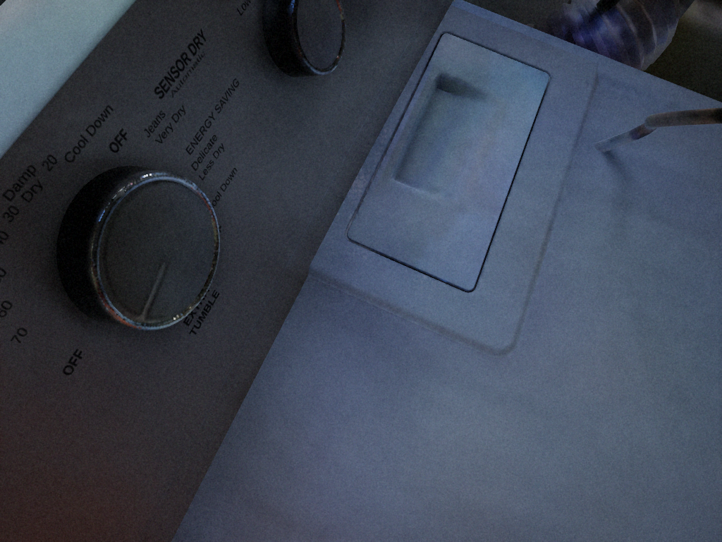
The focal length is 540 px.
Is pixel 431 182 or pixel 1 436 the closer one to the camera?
pixel 1 436

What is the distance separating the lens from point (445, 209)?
0.39m

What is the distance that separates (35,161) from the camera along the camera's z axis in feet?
0.64

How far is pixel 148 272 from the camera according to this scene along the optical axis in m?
0.22

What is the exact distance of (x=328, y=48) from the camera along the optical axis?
0.30 m

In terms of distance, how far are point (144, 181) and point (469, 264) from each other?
227 millimetres

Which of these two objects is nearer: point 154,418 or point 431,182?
point 154,418

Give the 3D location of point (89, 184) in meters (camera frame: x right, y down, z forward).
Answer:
(-0.105, -0.034, 0.210)

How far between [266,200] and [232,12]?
97 mm

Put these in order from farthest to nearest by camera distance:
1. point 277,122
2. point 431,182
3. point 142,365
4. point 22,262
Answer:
1. point 431,182
2. point 277,122
3. point 142,365
4. point 22,262

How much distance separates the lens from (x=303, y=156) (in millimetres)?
329

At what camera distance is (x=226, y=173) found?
0.909ft

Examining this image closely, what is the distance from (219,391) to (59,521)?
0.10 meters

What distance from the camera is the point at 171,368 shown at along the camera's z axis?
10.56 inches

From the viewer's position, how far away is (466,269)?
14.52 inches

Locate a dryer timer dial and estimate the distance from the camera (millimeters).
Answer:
(168, 262), 228 millimeters

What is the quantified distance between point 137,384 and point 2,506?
0.220 ft

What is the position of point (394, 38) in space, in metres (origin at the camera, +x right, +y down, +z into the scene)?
(0.024, -0.169, 0.393)
